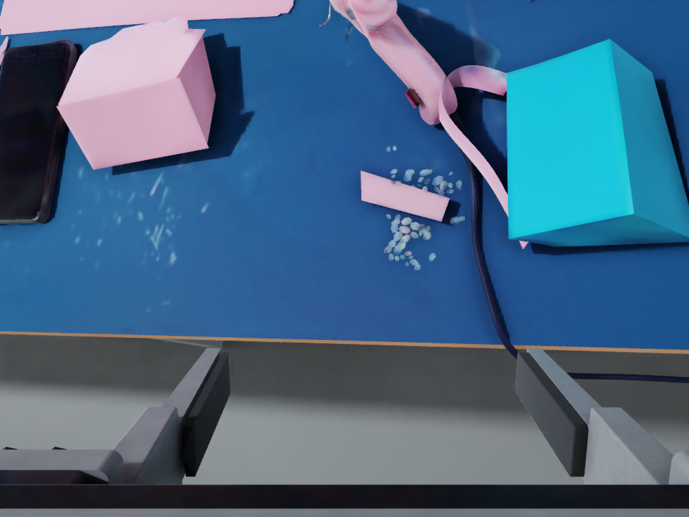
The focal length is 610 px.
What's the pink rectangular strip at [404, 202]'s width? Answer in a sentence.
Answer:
Side to side, the width of the pink rectangular strip at [404, 202] is about 0.018 m.
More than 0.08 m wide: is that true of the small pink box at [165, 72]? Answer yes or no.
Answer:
yes
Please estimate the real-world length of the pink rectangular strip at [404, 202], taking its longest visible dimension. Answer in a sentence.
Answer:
A ruler laid along the pink rectangular strip at [404, 202] would read about 0.060 m.
